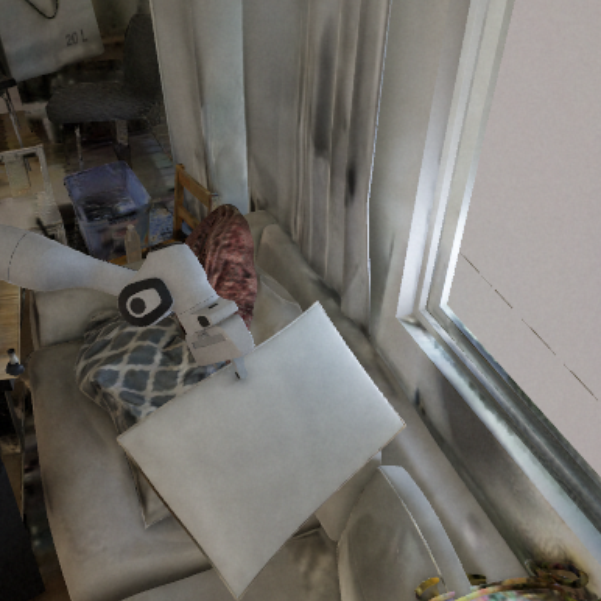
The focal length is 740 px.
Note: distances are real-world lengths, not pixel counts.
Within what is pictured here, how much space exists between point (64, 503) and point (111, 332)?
569 mm

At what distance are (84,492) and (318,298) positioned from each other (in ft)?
2.968

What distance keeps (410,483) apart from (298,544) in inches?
16.99

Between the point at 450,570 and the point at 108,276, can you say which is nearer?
the point at 108,276

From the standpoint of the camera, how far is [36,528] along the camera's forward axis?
2461mm

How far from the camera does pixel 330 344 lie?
1579mm

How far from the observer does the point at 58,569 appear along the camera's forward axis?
2.357 metres

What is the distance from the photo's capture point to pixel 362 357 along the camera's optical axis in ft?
7.148

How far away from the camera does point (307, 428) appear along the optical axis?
57.11 inches

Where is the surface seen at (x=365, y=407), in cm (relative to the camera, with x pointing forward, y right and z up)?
(154.5, 13.2, -22.0)

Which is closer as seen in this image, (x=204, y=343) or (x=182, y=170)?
(x=204, y=343)

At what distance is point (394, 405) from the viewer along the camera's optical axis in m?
2.046

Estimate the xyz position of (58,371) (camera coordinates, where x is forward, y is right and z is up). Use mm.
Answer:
(2411, -794, -233)

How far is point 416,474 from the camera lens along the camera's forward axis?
189.4 cm

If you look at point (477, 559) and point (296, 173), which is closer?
point (477, 559)

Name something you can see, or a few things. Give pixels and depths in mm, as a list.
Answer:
- white throw pillow (209, 467): 1338 mm

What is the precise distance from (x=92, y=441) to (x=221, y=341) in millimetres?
985

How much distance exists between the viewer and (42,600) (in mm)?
2277
